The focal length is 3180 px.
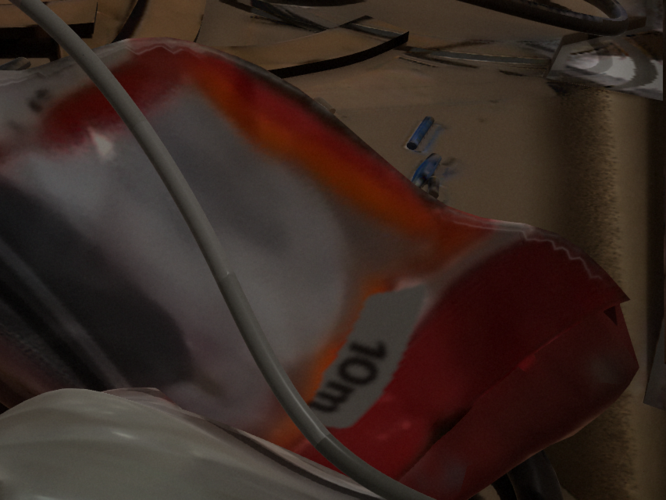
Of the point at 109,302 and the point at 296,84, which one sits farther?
the point at 296,84

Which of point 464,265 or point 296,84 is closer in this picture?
point 464,265

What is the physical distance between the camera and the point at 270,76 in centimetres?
63.0

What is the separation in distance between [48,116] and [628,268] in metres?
0.138

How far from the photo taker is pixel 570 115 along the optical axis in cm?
75.6

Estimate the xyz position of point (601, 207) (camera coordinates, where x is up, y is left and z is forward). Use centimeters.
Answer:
(1.0, -6.0, 71.3)

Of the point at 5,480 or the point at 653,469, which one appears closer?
the point at 5,480

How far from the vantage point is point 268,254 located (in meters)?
0.602

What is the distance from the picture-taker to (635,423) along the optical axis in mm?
627

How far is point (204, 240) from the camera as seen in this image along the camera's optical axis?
0.545m

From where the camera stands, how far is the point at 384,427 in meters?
0.563

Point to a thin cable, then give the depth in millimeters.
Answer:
(160, 162), 555 millimeters

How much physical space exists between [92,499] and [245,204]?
0.533 ft

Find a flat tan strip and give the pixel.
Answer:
(300, 56)

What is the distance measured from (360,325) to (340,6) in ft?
0.746

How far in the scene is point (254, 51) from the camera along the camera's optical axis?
762mm

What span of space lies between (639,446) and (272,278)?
0.081m

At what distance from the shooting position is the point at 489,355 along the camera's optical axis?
1.851 feet

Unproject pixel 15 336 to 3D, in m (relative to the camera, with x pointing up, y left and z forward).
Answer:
(-0.016, 0.058, 0.580)
